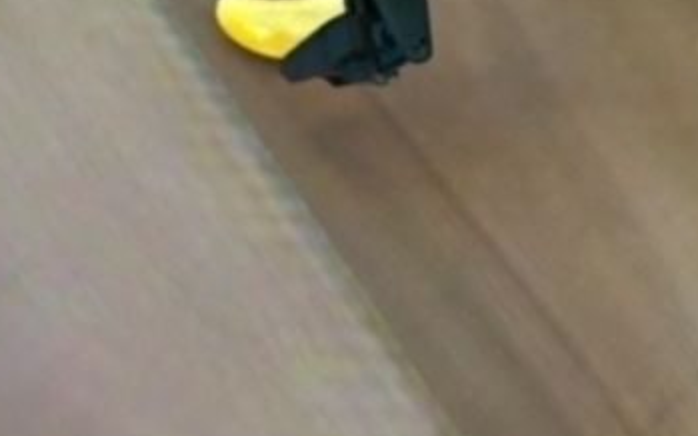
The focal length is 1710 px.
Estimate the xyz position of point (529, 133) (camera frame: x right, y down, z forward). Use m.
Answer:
(0.070, -0.033, 0.676)

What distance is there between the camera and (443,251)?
65.8 cm

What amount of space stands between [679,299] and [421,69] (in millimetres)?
134

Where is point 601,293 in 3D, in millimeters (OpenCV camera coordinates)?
(96, 29, 659)

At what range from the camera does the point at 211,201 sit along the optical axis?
51.0 cm

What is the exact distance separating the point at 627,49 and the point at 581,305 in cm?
10.8

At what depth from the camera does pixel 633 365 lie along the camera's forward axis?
0.652 meters

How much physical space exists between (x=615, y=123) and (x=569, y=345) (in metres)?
0.092

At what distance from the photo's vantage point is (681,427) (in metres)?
0.647

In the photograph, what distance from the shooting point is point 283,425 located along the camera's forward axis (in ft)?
1.614

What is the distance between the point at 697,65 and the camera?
0.691m

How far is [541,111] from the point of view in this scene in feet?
2.228

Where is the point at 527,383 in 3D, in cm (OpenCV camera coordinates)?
(6.7, 6.2, 64.6)

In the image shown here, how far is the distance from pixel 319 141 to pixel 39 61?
17.1cm

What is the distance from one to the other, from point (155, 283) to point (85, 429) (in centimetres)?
4.8

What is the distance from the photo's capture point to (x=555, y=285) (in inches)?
25.92

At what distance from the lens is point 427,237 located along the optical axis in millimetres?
659
